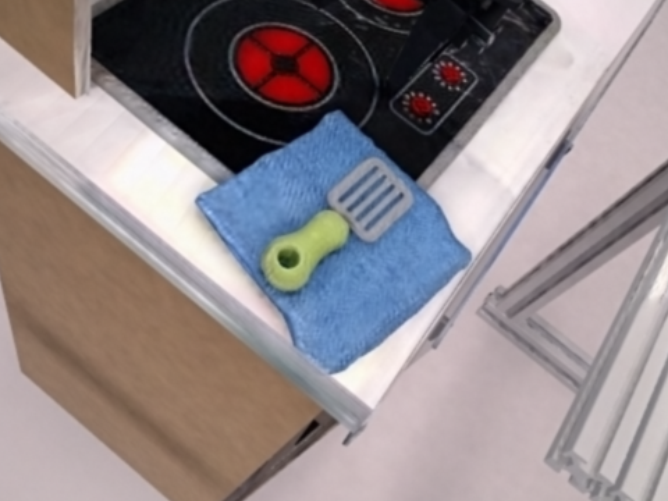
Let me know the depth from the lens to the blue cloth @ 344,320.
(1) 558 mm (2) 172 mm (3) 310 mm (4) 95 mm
3
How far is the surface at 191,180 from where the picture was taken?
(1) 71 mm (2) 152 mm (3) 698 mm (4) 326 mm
4
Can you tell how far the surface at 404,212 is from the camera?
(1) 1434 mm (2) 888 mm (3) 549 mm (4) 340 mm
4
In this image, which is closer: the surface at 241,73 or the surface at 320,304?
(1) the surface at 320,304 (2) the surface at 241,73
1
